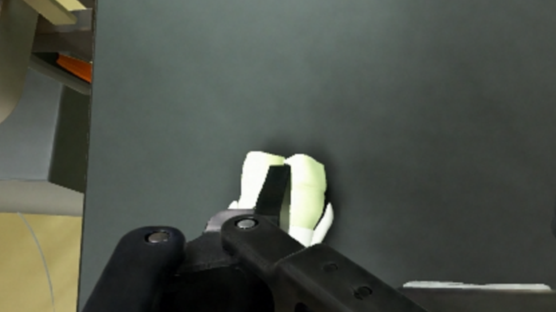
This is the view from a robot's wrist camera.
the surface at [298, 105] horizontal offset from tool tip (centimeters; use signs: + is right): -4.7
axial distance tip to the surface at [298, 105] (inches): 3.7
